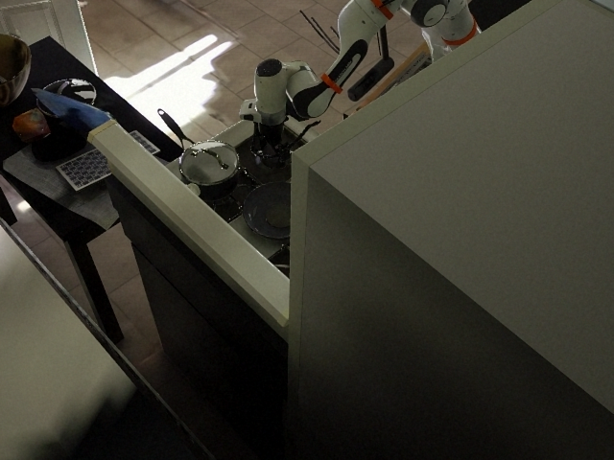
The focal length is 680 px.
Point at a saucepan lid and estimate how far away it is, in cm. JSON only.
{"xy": [201, 168], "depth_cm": 188.4}
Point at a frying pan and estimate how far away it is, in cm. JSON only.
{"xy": [274, 196], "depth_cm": 199.1}
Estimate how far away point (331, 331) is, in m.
1.258
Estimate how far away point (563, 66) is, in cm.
115.1
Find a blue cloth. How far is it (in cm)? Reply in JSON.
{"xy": [84, 122], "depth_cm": 236.6}
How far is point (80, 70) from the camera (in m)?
2.584
